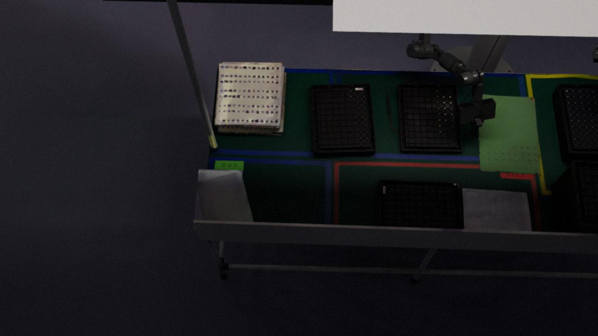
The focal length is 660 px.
Based on this photo, what's the distance between the point at 334,192 and the white papers at 209,175?
A: 1.0 ft
B: 0.5 ft
C: 1.9 ft
C

What's the straight distance from the point at 316,91 over to the point at 324,113?
A: 0.8 ft
B: 0.4 ft
C: 2.4 ft
D: 1.3 ft
B

depth of the point at 311,156
A: 10.2 ft
B: 19.8 ft
A

Looking at this photo, what's the depth of the point at 452,207?
A: 9.8 ft
B: 4.8 ft
A

Please estimate how far the point at 247,171 lies from the light green sheet at 505,129.
A: 4.1 ft
B: 13.9 ft
C: 6.1 ft
D: 9.2 ft
A

